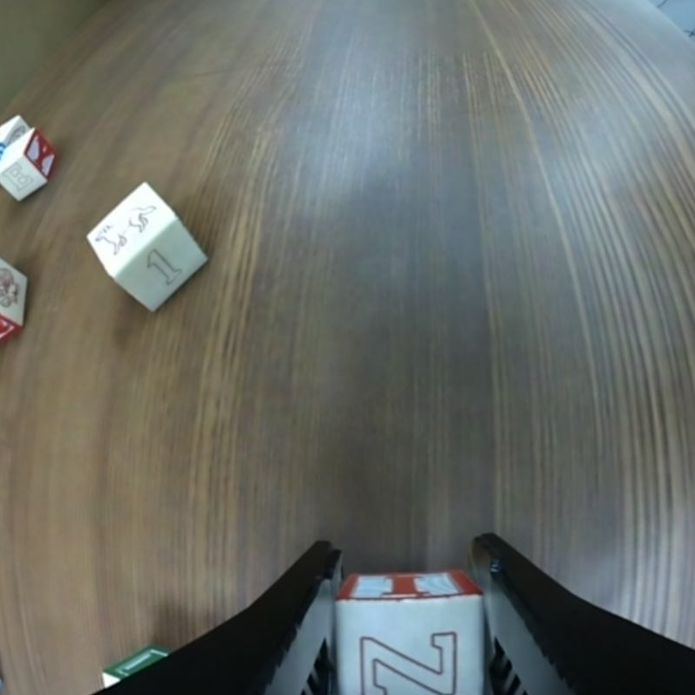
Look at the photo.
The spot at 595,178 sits 140 millimetres from the camera.
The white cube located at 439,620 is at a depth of 60 millimetres.
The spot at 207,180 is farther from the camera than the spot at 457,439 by 48 millimetres.
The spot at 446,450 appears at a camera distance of 111 millimetres.
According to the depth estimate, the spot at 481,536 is 75 millimetres from the camera.
